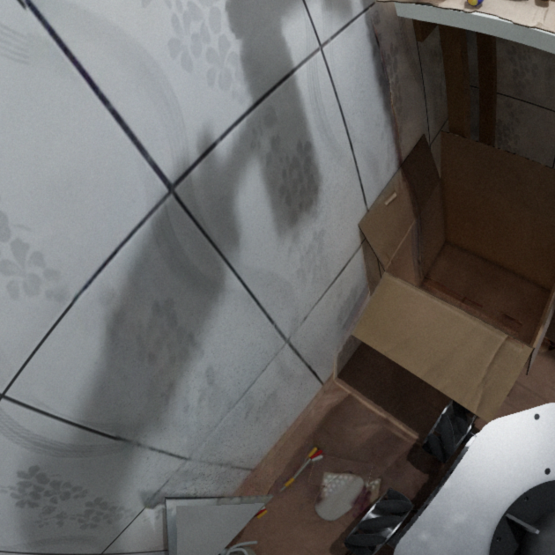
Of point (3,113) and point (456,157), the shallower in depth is point (3,113).
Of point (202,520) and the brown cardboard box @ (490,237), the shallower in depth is point (202,520).
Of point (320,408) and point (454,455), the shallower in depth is point (454,455).
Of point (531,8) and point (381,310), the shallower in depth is point (531,8).
